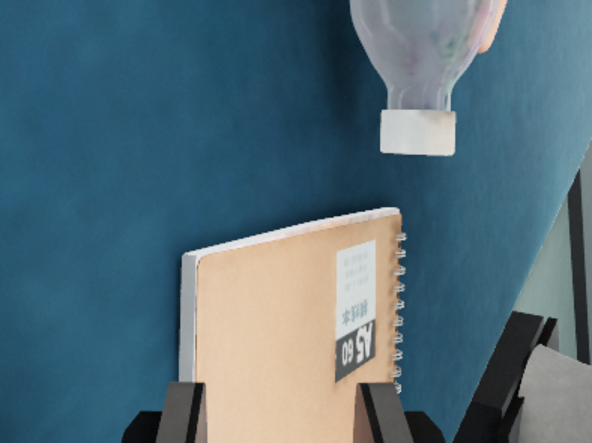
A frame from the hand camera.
the surface at (247,54) distance to camera (centimeters): 22.2
the clear plastic bottle at (401,128) distance to camera (centimeters): 26.2
the surface at (519,379) distance to camera (centimeters): 58.4
the surface at (332,126) distance to camera (centimeters): 27.7
the surface at (269,433) distance to camera (centimeters): 24.6
